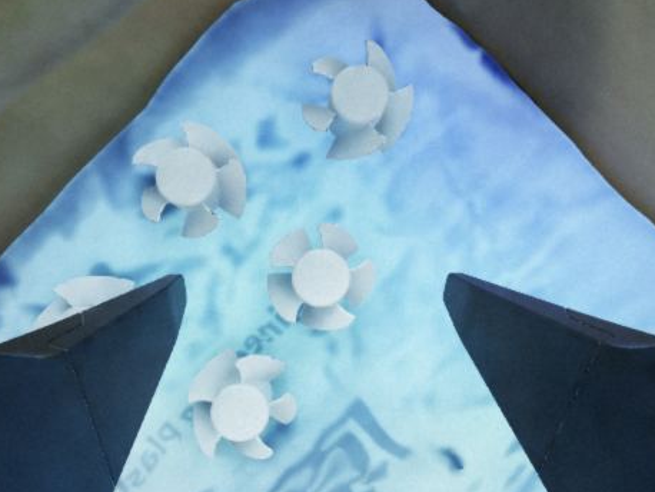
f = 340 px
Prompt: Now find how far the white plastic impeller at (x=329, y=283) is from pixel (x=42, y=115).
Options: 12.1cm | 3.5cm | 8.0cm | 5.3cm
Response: 12.1cm

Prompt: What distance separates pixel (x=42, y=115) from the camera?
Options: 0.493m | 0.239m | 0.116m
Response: 0.116m

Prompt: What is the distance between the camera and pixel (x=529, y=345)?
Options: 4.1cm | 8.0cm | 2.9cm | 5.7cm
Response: 8.0cm

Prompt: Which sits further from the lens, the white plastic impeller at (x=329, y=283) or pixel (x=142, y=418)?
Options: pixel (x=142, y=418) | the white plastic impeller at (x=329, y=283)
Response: the white plastic impeller at (x=329, y=283)

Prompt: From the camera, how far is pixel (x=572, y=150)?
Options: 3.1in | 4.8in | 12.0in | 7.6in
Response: 7.6in

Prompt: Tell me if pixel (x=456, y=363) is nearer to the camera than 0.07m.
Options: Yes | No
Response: No

